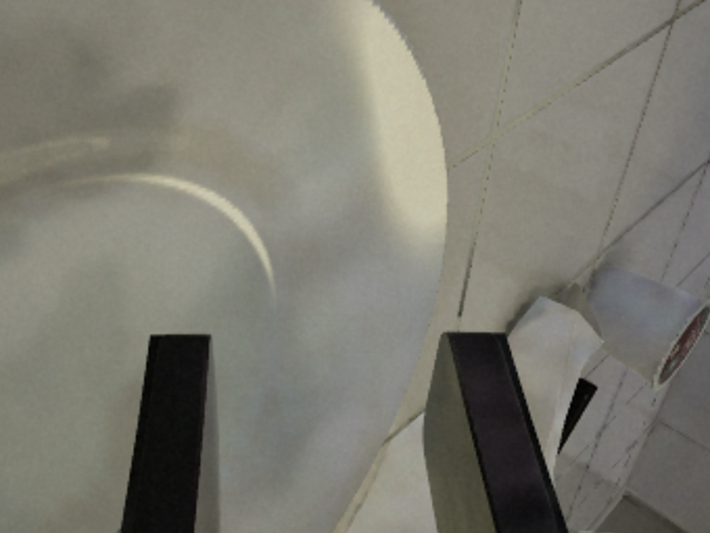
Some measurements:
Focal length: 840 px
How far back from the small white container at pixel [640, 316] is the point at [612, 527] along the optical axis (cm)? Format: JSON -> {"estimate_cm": 49.5}
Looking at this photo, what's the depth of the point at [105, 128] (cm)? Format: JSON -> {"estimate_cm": 12.2}
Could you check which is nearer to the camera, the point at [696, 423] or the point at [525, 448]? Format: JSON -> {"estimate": "point at [525, 448]"}
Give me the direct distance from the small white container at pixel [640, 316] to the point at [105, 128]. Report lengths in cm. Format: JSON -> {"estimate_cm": 31.2}
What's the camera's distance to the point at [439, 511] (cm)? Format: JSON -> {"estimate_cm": 10.3}
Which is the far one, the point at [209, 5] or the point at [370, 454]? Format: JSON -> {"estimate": "point at [370, 454]"}
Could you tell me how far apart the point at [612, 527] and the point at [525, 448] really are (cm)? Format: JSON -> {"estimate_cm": 86.7}
